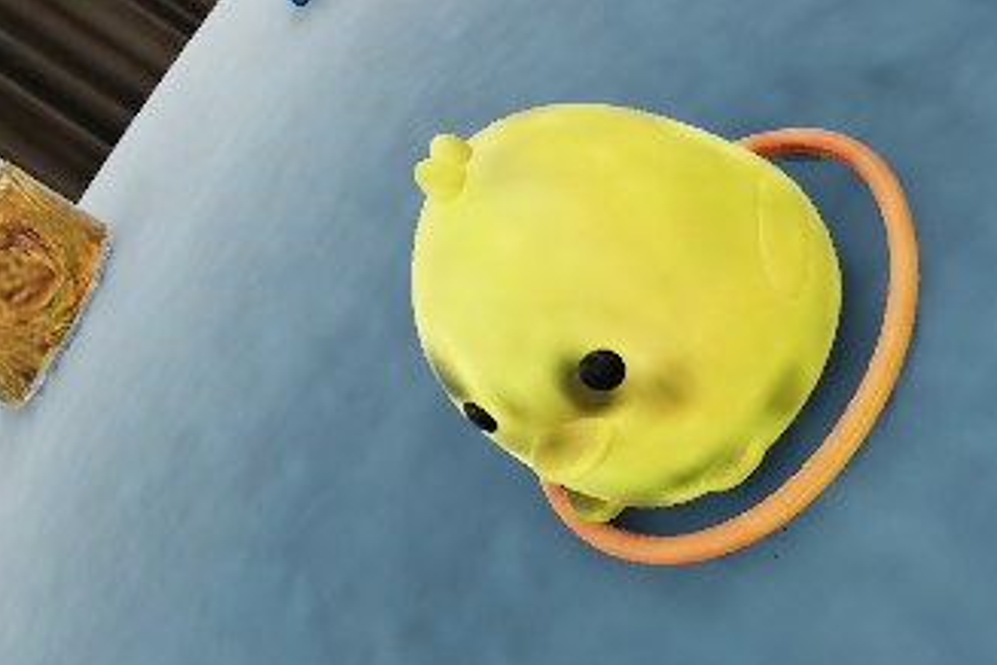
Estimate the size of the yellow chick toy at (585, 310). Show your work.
Real size ≈ 3.5 cm
Edges: (424, 351), (831, 249)
Apparent size = √((831 − 424)² + (351 − 249)²) = 420 px
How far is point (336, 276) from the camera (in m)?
0.164
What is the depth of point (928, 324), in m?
0.073
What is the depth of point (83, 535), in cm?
19.8
